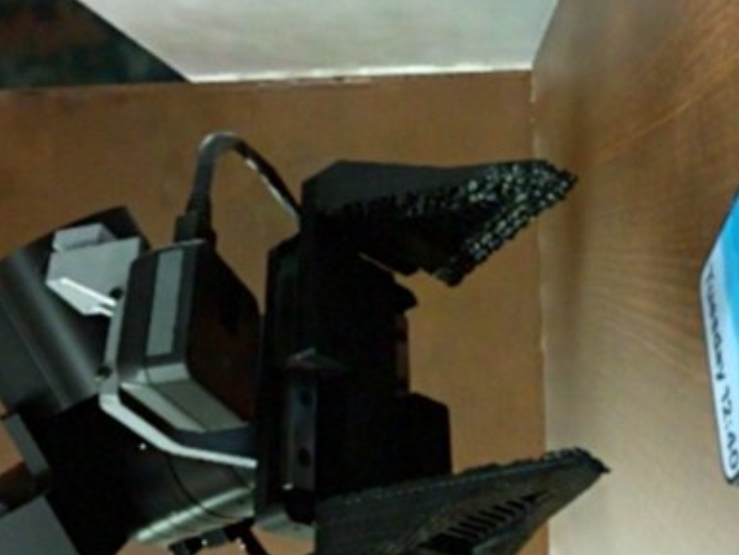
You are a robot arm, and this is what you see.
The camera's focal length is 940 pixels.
What's the camera depth reading for the surface at (425,496)? Round it. Don't use digits.

Twenty-five centimetres

How far away from the viewer does the surface at (169,388) sit? Round it. Don't use digits.

Twenty-four centimetres

How far is the surface at (338,546) from where the picture was taken? Round it. Don't use digits.

Twenty-six centimetres

Range to the surface at (638,127)? Round it. Don't use digits.

Forty-four centimetres

Tell me the distance from the viewpoint to the surface at (281,6). Round it. Don't use digits.

Seventy-five centimetres

the depth at the surface at (273,85)? Round it. Don't use digits.

Ninety-nine centimetres

Estimate the camera's range to the surface at (45,168). Round it. Don't use digits.

One hundred two centimetres

